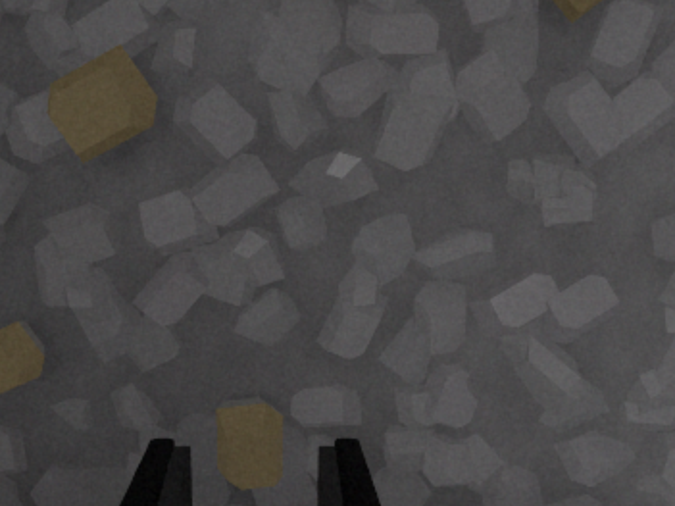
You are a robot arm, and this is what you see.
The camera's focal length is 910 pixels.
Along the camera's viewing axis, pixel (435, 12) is 16cm out.
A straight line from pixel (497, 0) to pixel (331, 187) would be 4cm long.
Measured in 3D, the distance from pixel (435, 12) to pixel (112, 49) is 6cm.
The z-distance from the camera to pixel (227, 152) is 16cm.
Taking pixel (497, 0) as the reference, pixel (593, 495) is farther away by 3cm.
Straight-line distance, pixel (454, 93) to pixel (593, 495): 9cm.
